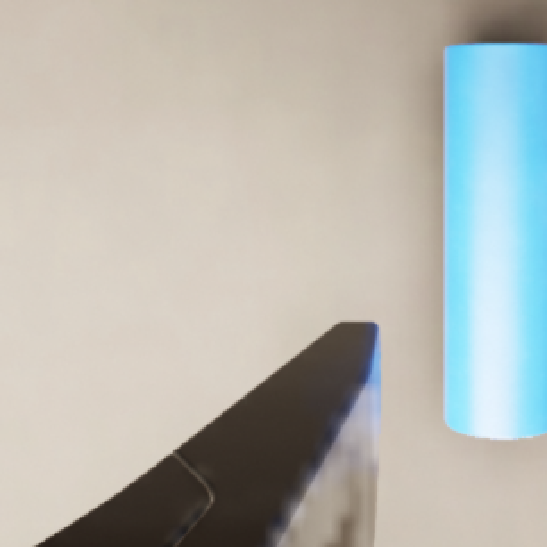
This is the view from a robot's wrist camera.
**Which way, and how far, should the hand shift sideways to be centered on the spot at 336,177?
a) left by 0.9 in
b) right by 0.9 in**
a)

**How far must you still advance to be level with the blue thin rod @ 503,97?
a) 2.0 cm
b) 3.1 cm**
b)

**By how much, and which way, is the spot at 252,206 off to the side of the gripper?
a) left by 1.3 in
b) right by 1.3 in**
a)

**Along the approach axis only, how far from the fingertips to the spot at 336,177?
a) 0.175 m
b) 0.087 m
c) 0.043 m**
c)

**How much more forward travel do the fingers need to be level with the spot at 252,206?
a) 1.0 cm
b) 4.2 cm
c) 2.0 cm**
b)

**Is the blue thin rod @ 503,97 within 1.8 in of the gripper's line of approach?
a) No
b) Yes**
b)

